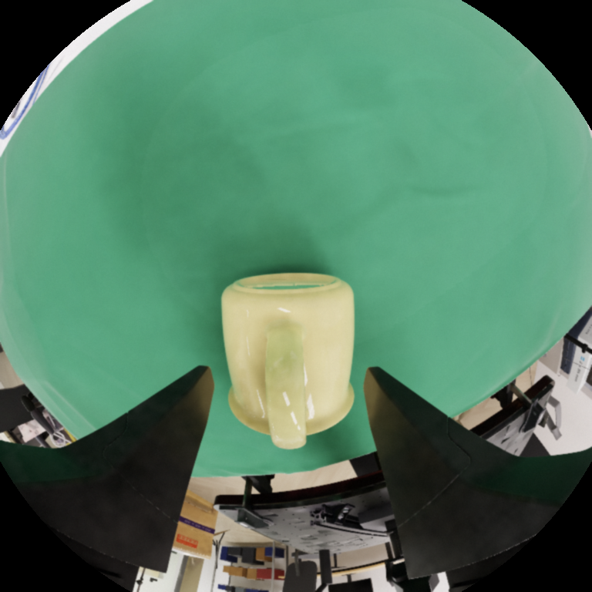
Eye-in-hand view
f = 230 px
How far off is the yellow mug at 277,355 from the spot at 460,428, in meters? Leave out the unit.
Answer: 0.071
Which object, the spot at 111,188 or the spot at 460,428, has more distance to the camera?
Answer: spot at 111,188
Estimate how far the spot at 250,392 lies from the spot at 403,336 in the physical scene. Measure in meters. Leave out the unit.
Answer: 0.158
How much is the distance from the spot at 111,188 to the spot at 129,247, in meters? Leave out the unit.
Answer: 0.065
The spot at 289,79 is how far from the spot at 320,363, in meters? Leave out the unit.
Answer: 0.220
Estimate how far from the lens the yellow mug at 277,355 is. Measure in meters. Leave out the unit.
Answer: 0.093
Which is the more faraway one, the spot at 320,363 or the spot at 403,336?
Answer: spot at 403,336
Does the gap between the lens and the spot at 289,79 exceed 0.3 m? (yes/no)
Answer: No.
